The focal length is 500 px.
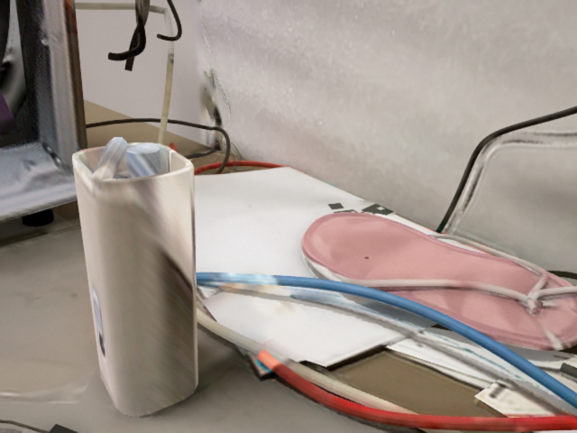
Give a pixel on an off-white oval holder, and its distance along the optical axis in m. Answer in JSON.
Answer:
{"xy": [142, 206], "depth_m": 0.168}

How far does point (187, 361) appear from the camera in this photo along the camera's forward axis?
0.689 ft

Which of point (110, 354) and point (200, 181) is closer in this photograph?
point (110, 354)

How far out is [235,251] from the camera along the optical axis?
0.327m

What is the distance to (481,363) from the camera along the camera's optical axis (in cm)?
24.8

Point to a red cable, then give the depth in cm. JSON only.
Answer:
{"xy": [374, 417], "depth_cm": 20.6}

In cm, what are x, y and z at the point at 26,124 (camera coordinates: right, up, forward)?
(-17.1, 6.0, 32.3)

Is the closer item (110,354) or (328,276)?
(110,354)

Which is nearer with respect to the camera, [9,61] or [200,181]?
[9,61]

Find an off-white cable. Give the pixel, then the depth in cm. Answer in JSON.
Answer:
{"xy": [347, 391], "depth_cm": 22.1}

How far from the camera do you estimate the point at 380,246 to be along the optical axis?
0.327m

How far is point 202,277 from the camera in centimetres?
28.9

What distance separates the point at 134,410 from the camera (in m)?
0.205

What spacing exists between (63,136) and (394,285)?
0.783 ft

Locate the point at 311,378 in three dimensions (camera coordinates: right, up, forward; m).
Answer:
(0.011, -0.074, 0.227)

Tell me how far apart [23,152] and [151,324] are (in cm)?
19.6

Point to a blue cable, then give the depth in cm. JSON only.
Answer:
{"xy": [351, 288], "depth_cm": 26.5}

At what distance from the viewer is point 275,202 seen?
39.0cm

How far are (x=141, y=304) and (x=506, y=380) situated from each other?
17.2 centimetres

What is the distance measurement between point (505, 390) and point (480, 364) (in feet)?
0.066

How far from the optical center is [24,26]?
29.9 cm
